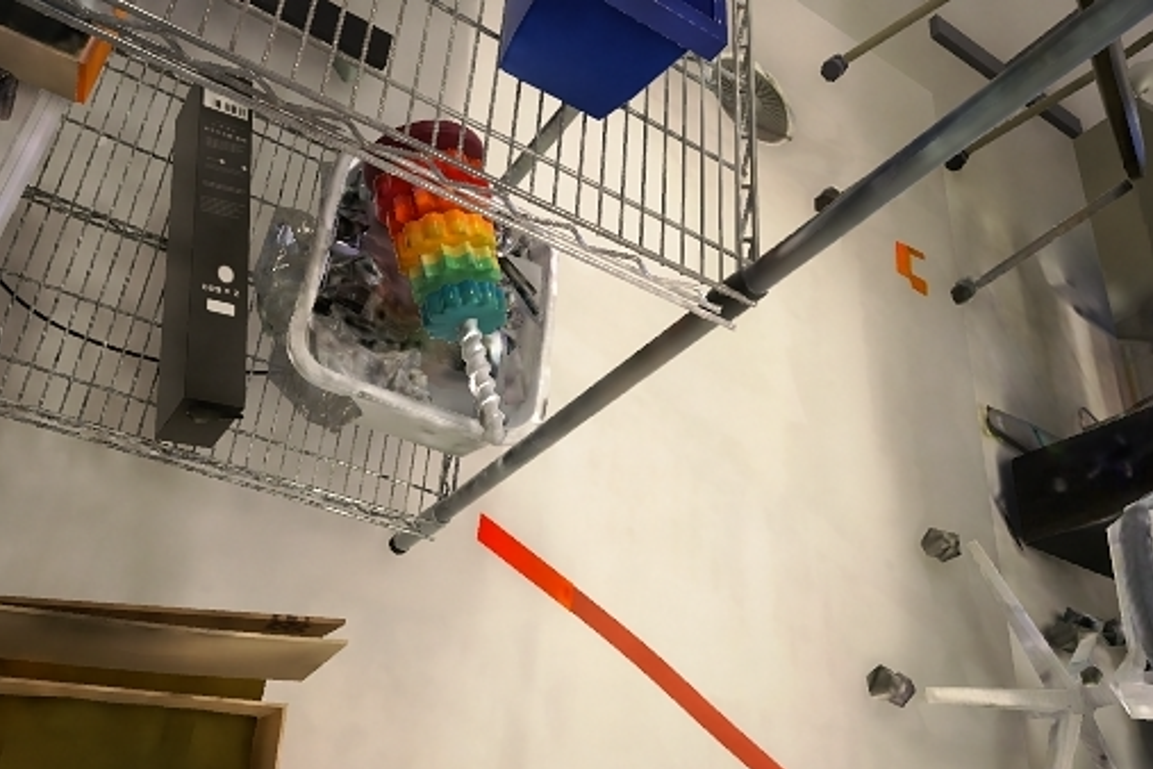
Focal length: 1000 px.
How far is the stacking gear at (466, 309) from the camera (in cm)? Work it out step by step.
Physical size ≈ 10.0 cm
Endpoints: (420, 319), (504, 301)
Apparent size = √((504 − 420)² + (319 − 301)²) = 86 px
Distance = focal length × physical size / apparent size = 1000 × 10.0 / 86 = 116.3 cm
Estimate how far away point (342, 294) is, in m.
1.16
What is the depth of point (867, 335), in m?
2.19
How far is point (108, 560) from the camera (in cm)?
116.7
